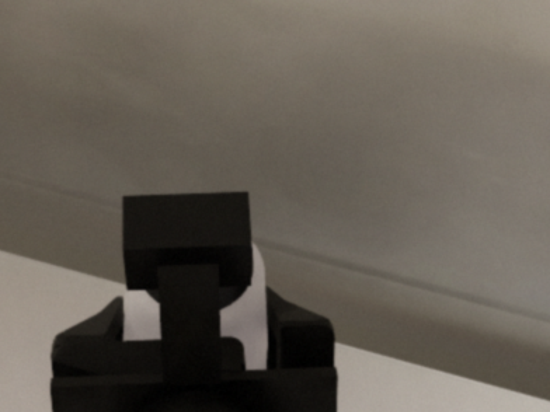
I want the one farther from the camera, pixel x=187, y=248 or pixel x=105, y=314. pixel x=105, y=314
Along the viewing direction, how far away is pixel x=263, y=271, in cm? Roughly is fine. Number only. 54
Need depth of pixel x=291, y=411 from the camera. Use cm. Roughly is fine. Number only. 50
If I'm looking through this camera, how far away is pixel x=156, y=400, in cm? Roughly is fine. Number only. 49
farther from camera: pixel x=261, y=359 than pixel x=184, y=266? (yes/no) Yes
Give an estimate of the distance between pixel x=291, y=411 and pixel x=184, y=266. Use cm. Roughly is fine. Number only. 8
